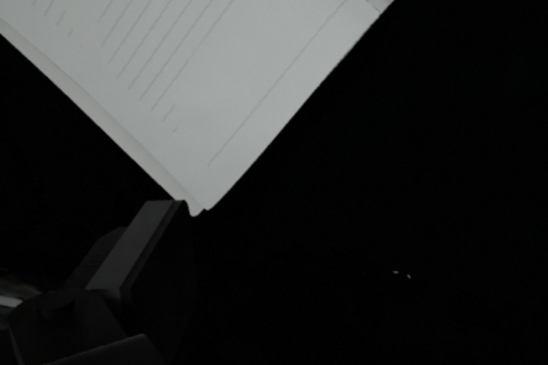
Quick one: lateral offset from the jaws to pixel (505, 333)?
Right: 0.072 m
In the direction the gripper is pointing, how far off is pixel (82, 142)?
0.254 m
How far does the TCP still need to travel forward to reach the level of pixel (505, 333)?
0.226 m
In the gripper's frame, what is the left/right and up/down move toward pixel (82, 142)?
Left: 0.151 m, then down: 0.063 m
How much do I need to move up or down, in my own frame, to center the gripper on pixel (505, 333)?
Down: 0.159 m
